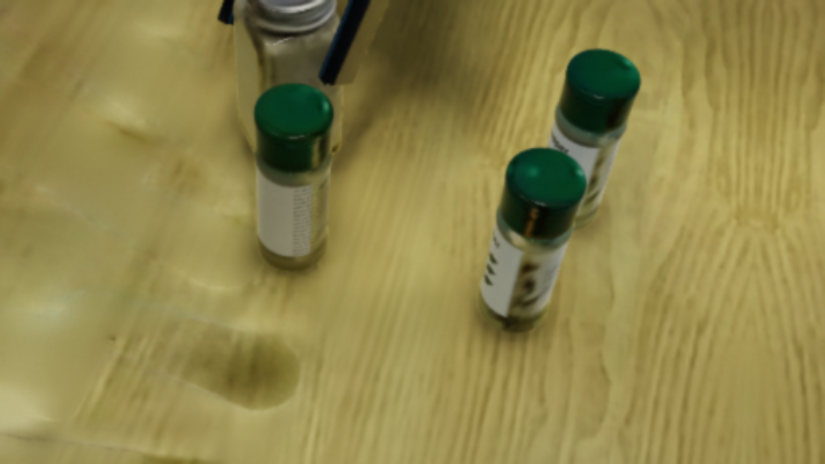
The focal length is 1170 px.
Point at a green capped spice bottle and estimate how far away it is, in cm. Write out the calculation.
Location: (282, 218)
Edge pixels: (258, 208), (328, 211)
Span in the image = √((328 − 258)² + (211 − 208)²) = 70 px
Actual span ≈ 3.3 cm
Distance from the camera = focal length × actual span / span in the image = 1170 × 3.3 / 70 = 55.2 cm
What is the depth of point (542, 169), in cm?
50.2
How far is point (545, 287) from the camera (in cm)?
54.1
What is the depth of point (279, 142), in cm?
50.3
